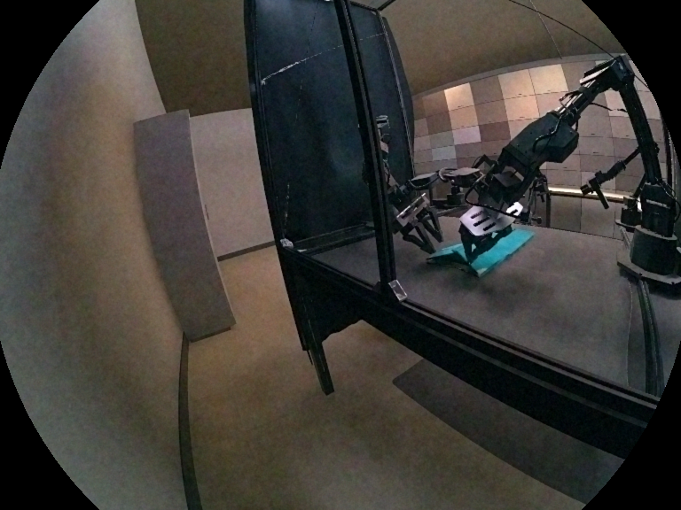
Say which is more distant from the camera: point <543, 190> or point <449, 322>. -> The farther one is point <543, 190>.
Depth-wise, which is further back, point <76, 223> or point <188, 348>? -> It would be point <188, 348>.
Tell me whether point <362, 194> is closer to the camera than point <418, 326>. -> no
